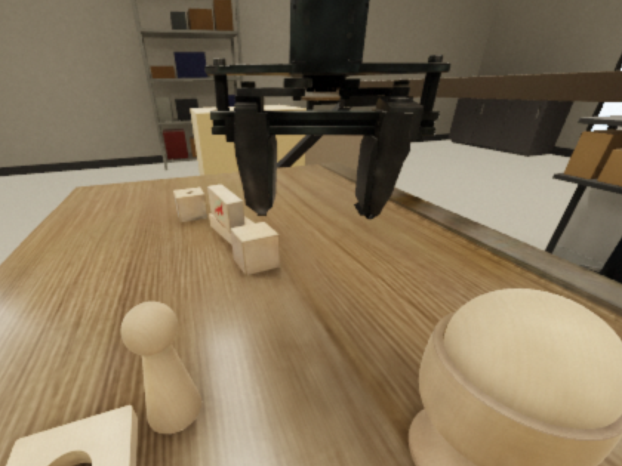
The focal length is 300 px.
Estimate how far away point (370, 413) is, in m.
0.134
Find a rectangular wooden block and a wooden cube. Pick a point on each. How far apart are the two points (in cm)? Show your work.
Rectangular wooden block: at (233, 204), depth: about 25.7 cm
Wooden cube: at (265, 249), depth: about 23.1 cm
Difference across the image: about 4.9 cm
Depth difference = 25.7 - 23.1 = 2.6 cm
Distance = sqrt(difference across the image^2 + depth difference^2) = sqrt(4.9^2 + 2.6^2) = 5.5 cm
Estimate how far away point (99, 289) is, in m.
0.223
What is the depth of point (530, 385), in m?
0.072
